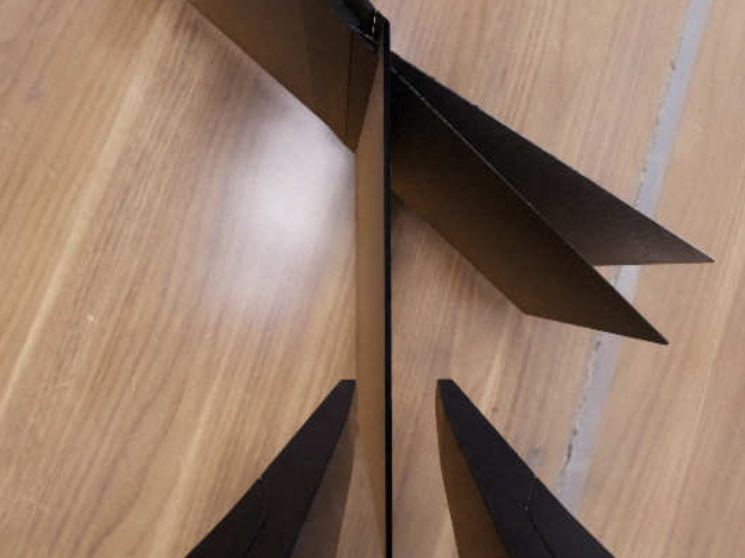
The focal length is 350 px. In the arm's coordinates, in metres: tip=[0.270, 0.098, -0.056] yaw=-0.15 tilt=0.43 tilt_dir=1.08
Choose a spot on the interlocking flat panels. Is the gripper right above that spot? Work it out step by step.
Interlocking flat panels: at (426, 159)
Where the gripper would land: (389, 378)
Offset right in the image ≈ 0.023 m
Offset up in the image ≈ 0.083 m
Image right, in the arm's axes = (cos(yaw), sin(yaw)) = (cos(-0.15), sin(-0.15)) = (0.989, -0.149)
Image up, in the arm's axes = (-sin(yaw), cos(yaw)) = (0.149, 0.989)
Move = offset right · image right + offset up · image up = 0.023 · (0.989, -0.149) + 0.083 · (0.149, 0.989) = (0.035, 0.079) m
Goal = tip + move = (0.270, 0.098) + (0.035, 0.079) = (0.305, 0.177) m
Distance to move = √(0.035² + 0.079²) = 0.086 m
Lined up (within 0.02 m)? 0.086 ≥ 0.02, so no
